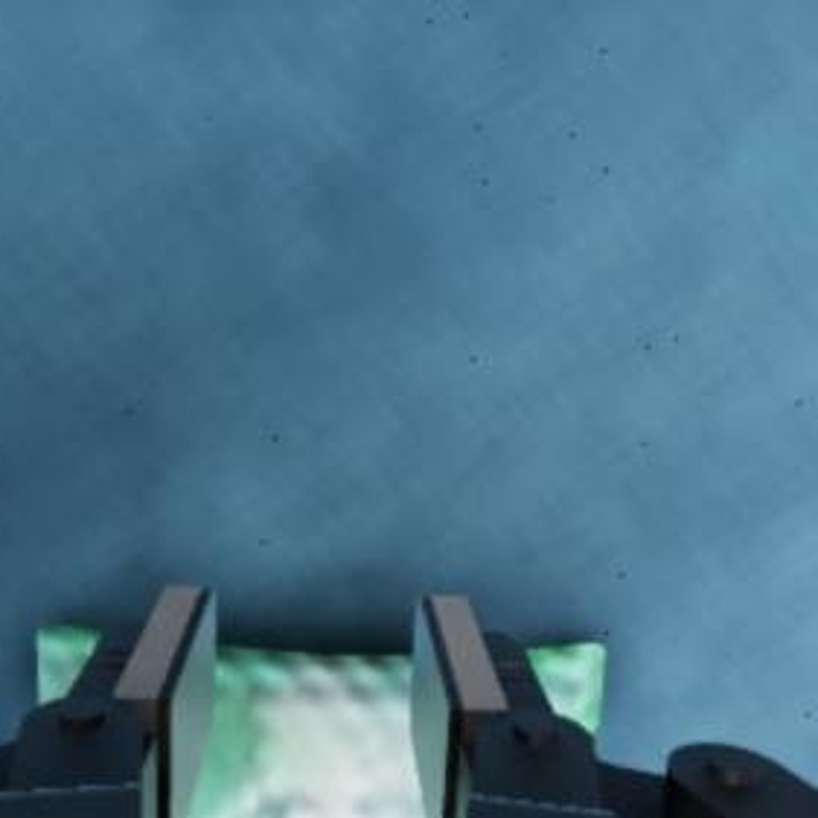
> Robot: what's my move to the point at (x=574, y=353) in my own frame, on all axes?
Head 42 millimetres right, 40 millimetres up and 32 millimetres forward.
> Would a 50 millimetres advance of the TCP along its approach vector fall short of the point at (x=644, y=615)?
No.
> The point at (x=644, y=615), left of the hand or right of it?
My answer: right.
